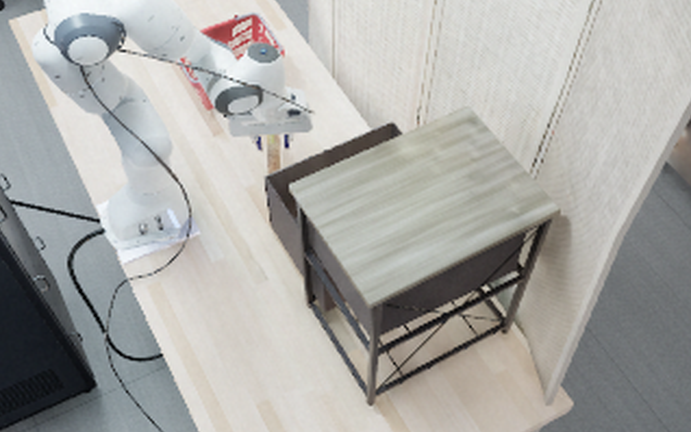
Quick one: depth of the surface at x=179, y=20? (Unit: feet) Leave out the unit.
4.9
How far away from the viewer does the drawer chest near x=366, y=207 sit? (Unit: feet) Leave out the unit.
4.7
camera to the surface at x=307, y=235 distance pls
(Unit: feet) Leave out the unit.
5.3
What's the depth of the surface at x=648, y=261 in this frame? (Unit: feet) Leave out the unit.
9.4
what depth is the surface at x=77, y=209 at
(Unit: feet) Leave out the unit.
9.8
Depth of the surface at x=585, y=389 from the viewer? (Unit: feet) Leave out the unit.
8.4
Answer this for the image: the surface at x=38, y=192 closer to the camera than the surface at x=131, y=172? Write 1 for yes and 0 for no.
0
